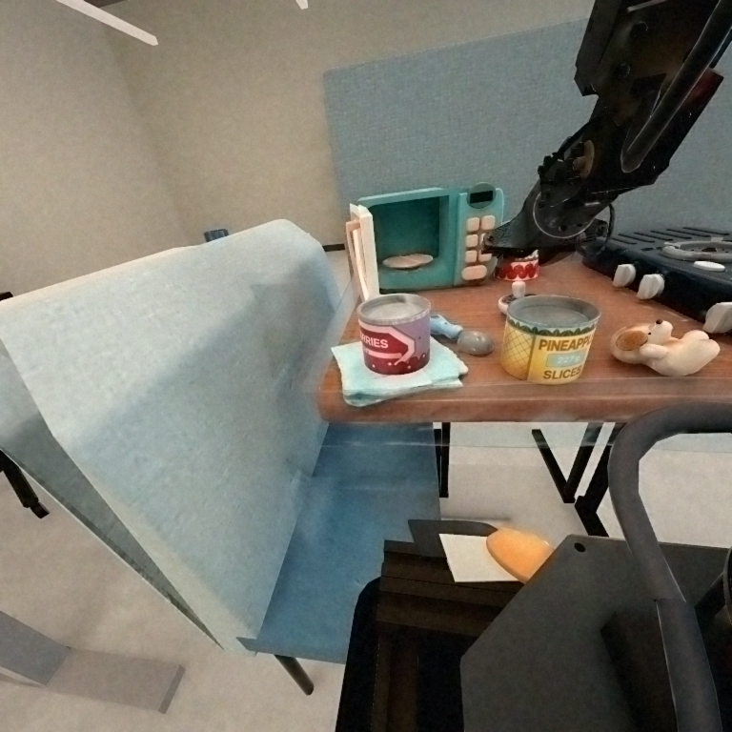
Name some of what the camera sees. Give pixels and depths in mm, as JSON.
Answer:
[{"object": "toy dog", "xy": [658, 343], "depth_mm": 242}]

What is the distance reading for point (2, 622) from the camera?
1.962 ft

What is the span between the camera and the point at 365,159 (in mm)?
502

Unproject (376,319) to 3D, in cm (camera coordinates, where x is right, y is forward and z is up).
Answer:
(0.8, 25.0, 3.9)

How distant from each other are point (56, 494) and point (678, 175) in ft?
2.766

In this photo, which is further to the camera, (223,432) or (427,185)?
(427,185)

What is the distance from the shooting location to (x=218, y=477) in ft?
0.905

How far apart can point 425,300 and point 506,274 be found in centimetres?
28.0

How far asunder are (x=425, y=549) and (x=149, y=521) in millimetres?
189

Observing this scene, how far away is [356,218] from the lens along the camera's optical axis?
431 mm

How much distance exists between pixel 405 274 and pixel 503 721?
473 millimetres

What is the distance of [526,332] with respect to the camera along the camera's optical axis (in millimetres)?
239

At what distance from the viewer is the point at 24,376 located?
183 mm

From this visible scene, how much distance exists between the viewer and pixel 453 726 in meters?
0.142

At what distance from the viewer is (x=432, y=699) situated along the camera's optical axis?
151 mm

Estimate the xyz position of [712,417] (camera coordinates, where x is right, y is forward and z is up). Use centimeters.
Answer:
(9.6, 8.3, -1.4)

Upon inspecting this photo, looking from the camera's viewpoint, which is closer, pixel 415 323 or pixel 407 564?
pixel 407 564

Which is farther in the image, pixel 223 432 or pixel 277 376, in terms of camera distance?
pixel 277 376
